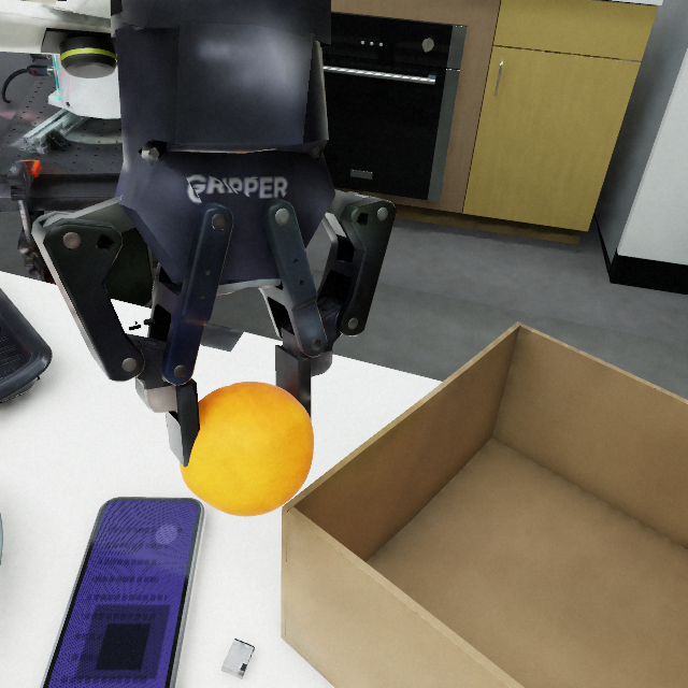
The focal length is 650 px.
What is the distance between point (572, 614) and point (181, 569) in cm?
24.6

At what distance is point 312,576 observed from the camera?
33.2 cm

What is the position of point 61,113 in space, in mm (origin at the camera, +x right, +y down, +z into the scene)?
(-427, -349, 989)

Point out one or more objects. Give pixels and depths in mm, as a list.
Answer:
- small usb plug shell (237, 667): 370 mm
- orange toy (253, 466): 250 mm
- phone (102, 626): 377 mm

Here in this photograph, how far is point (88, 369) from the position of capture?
0.575m

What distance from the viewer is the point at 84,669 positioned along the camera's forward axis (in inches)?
14.06

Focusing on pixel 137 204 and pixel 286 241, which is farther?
pixel 286 241

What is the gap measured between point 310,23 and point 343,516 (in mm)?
261

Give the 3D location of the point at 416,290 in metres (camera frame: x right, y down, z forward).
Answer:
(0.239, -0.175, 2.151)

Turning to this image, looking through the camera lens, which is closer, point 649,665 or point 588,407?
point 649,665

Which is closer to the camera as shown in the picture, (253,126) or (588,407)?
(253,126)

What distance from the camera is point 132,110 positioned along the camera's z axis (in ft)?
0.697

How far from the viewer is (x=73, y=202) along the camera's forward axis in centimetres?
85.8

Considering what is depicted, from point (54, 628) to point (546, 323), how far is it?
185.7 centimetres

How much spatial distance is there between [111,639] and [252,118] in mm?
307

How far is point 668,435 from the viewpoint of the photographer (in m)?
0.427

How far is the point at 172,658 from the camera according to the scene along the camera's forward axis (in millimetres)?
365

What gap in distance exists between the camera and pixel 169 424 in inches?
10.54
